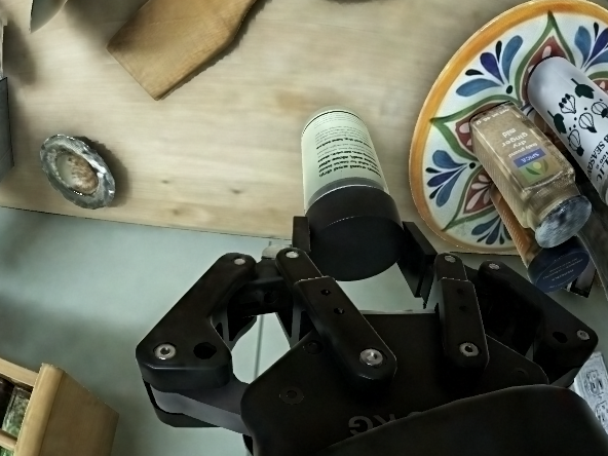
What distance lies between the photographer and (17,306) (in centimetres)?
24.1

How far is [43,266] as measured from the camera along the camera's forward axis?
0.913 ft

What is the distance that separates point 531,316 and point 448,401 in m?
0.056

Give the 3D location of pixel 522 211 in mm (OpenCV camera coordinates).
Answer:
(140, -9, 187)

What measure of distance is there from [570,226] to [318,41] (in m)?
0.202

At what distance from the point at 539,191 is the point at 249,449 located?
19.8cm

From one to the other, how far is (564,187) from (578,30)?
0.412 feet

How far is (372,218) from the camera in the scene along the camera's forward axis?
0.466ft

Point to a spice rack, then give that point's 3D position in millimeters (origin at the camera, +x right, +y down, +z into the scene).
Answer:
[76, 443], at (-131, 129, 140)

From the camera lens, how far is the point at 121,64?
0.203m

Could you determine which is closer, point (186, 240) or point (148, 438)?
point (148, 438)

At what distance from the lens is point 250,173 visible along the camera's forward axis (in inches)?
11.14

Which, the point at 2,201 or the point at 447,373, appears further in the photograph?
the point at 2,201

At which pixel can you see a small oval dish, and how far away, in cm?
(70, 175), 27.5 cm

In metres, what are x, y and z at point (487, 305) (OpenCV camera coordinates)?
(0.074, 0.032, 0.122)

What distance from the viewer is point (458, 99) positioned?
8.33 inches

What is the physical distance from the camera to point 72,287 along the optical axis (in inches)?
10.66

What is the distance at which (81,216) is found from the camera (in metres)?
0.324

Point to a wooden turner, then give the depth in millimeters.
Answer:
(186, 3), 172 millimeters
